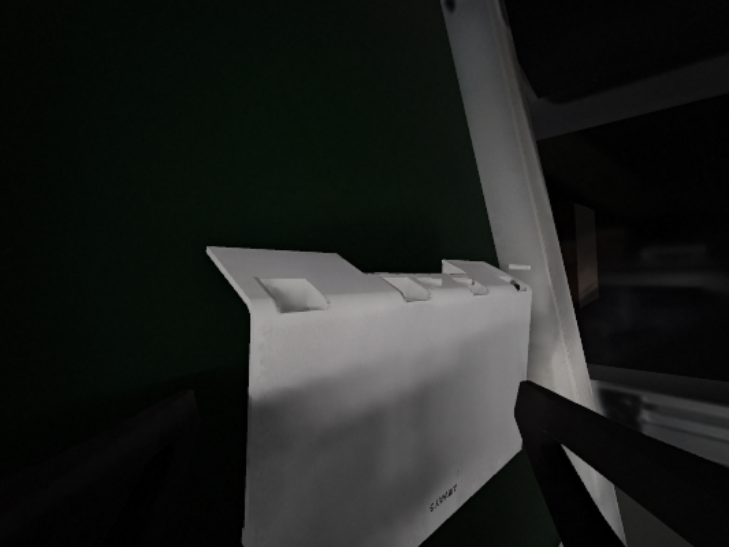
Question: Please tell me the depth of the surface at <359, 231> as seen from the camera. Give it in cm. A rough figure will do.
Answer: Roughly 19 cm from the viewpoint.

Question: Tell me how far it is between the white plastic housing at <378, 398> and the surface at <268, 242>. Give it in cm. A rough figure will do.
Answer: Straight line: 8 cm.

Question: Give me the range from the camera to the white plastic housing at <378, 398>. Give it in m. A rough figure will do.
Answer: Looks like 0.14 m.

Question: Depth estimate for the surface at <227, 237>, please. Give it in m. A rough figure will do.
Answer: About 0.14 m from the camera.

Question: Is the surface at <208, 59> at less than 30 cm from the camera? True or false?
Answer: True.

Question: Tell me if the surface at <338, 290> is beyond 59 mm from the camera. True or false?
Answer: True.

